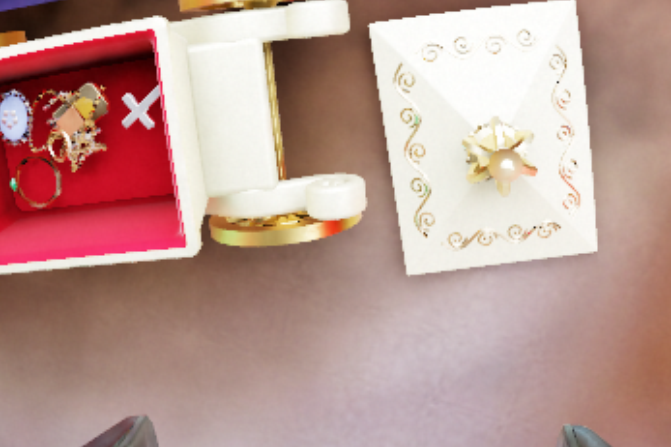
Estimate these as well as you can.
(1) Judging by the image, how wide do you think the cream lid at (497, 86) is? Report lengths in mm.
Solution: 75 millimeters
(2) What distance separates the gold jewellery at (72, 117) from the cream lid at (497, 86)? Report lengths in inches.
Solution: 5.7 inches
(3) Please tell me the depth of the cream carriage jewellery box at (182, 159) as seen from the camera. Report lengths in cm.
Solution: 19.5 centimeters
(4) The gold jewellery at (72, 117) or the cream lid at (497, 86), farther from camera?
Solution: the cream lid
